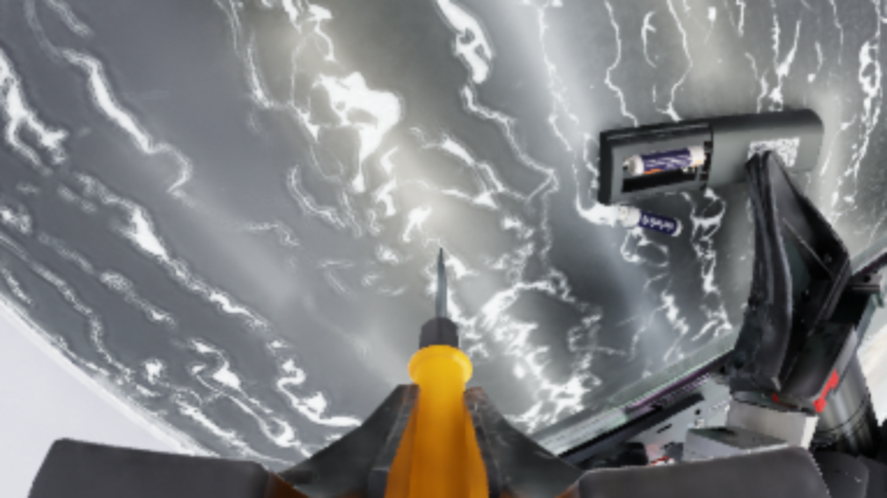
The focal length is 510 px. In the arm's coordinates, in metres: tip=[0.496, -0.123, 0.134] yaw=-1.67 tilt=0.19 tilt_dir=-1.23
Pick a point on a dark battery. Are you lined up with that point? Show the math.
Dark battery: at (672, 158)
Spot straight below the gripper: (392, 177)
Error right in the picture: about 0.137 m
Error up in the picture: about 0.011 m
Picture right, in the arm's axes = (cos(yaw), sin(yaw)) = (cos(-1.67), sin(-1.67)) = (-0.099, -0.995)
Picture up, in the arm's axes = (-sin(yaw), cos(yaw)) = (0.995, -0.099)
Move = error right * picture right + error up * picture up = 0.137 * (-0.099, -0.995) + 0.011 * (0.995, -0.099) = (-0.003, -0.137) m
Goal = tip + move = (0.496, -0.123) + (-0.003, -0.137) = (0.493, -0.260) m
Distance to move = sqrt((-0.003)^2 + (-0.137)^2) = 0.137 m
Lined up (within 0.02 m)? 0.137 >= 0.02, so no
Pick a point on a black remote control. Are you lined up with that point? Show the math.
Black remote control: at (737, 142)
Spot straight below the gripper: (392, 177)
Error right in the picture: about 0.181 m
Error up in the picture: about 0.018 m
Picture right, in the arm's axes = (cos(yaw), sin(yaw)) = (cos(-1.67), sin(-1.67)) = (-0.099, -0.995)
Picture up, in the arm's axes = (-sin(yaw), cos(yaw)) = (0.995, -0.099)
Move = error right * picture right + error up * picture up = 0.181 * (-0.099, -0.995) + 0.018 * (0.995, -0.099) = (0.000, -0.182) m
Goal = tip + move = (0.496, -0.123) + (0.000, -0.182) = (0.496, -0.305) m
Distance to move = sqrt(0.000^2 + (-0.182)^2) = 0.182 m
Lined up (within 0.02 m)? 0.182 >= 0.02, so no
